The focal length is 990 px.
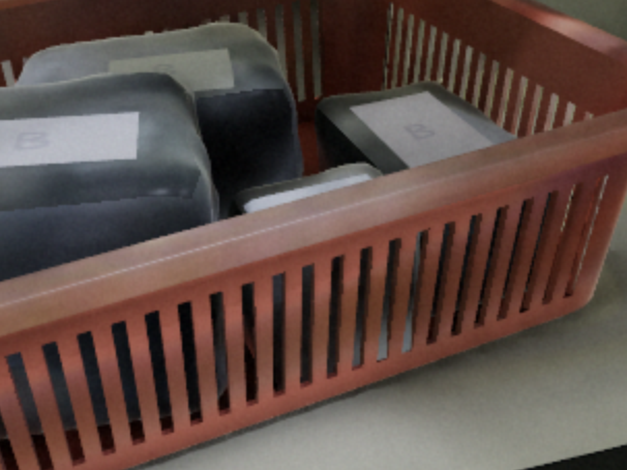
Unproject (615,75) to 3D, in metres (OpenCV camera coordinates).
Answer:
(0.113, -0.060, 0.374)

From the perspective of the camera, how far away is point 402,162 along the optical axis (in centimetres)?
37.3

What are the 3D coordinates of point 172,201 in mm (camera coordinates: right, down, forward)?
(-42, -10, 295)

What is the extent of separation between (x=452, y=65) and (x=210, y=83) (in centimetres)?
14.0

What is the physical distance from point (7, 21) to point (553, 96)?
0.822 ft

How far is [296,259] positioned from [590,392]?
0.411 ft

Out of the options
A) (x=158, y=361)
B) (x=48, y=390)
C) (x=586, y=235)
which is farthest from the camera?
(x=586, y=235)

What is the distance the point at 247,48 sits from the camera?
40.7cm

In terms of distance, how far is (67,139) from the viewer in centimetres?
31.5

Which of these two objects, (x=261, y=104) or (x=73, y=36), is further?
(x=73, y=36)

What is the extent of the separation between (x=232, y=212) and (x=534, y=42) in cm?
15.5

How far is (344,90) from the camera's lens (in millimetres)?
546

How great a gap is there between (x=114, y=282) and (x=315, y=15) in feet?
1.09

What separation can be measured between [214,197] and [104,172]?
4.7 centimetres

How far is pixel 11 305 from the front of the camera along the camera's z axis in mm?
252

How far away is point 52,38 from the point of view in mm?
469

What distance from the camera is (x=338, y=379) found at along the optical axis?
348 mm

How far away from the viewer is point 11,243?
289 millimetres

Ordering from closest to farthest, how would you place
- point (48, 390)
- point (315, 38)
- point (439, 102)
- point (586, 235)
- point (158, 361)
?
point (48, 390)
point (158, 361)
point (586, 235)
point (439, 102)
point (315, 38)

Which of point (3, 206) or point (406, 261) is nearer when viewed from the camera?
point (3, 206)

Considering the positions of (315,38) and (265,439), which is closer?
(265,439)

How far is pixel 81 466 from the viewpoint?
0.32 m

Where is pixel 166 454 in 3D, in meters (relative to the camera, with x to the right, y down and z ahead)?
(-0.049, 0.074, 0.332)
